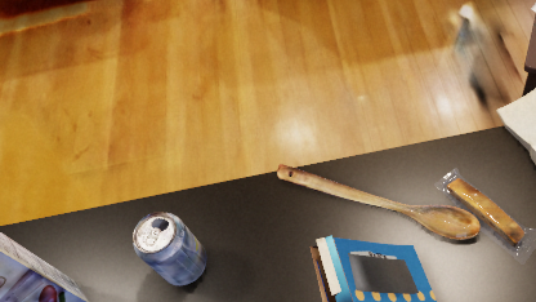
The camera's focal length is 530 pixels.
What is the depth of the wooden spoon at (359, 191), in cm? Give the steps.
Real size ≈ 30.8 cm
Edges: (279, 165), (479, 231)
Size in the image = √((479 − 279)² + (231 − 165)²) = 211 px
Distance = focal length × real size / size in the image = 530 × 30.8 / 211 = 77.4 cm
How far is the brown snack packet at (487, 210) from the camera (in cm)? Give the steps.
Real size ≈ 15.2 cm
Edges: (443, 176), (535, 248)
Size in the image = √((535 − 443)² + (248 − 176)²) = 117 px
Distance = focal length × real size / size in the image = 530 × 15.2 / 117 = 68.9 cm
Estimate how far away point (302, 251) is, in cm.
75.1
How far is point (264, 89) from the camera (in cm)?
189.6
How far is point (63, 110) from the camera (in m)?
1.944
